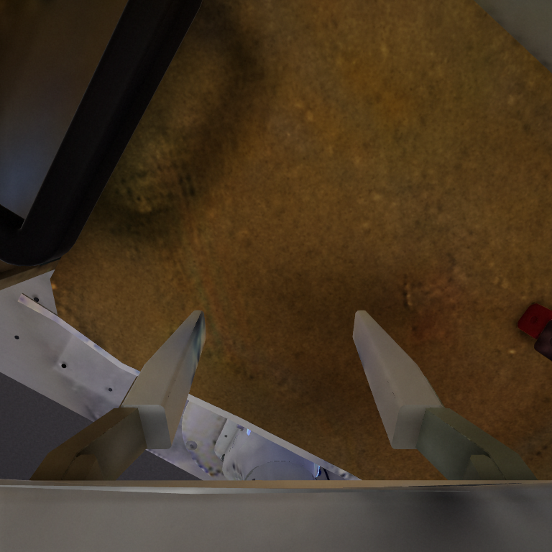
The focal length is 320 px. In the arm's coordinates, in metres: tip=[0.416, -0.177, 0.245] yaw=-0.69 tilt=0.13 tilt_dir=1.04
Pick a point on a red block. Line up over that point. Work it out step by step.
Red block: at (533, 315)
Going straight down, the gripper lands at: (281, 247)
Gap right in the image: about 0.272 m
Gap up in the image: about -0.070 m
Image right, in the arm's axes = (cos(yaw), sin(yaw)) = (cos(-0.69), sin(-0.69)) = (0.771, -0.637)
Image up, in the arm's axes = (-sin(yaw), cos(yaw)) = (0.637, 0.771)
Move = gap right * image right + gap up * image up = 0.272 * (0.771, -0.637) + (-0.070) * (0.637, 0.771) = (0.165, -0.227) m
New position = tip + move = (0.416, -0.177) + (0.165, -0.227) = (0.581, -0.404) m
Distance to move = sqrt(0.165^2 + (-0.227)^2) = 0.281 m
Already lined up (within 0.02 m)? 0.281 >= 0.02, so no
